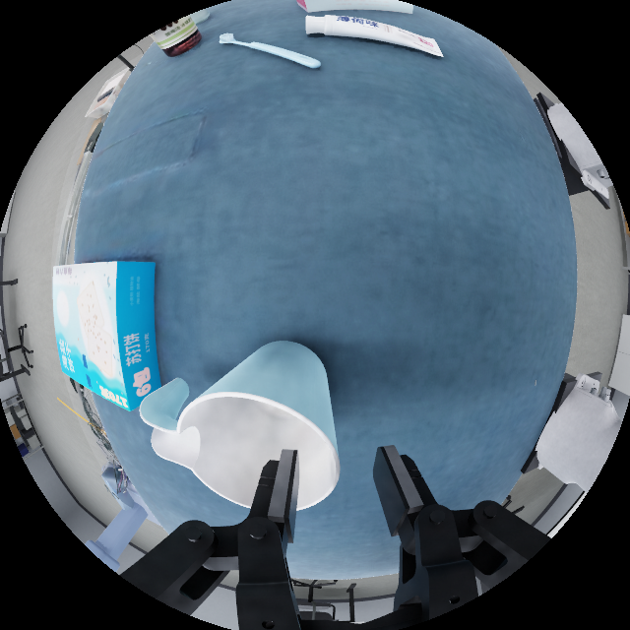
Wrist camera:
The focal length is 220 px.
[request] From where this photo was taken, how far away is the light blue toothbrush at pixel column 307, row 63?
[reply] 0.129 m
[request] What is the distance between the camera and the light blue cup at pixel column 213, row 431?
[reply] 0.116 m
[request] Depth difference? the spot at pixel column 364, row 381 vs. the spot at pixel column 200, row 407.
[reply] 0.081 m
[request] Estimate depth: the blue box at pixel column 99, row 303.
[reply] 0.133 m
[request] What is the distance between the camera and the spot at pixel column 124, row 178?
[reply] 0.162 m
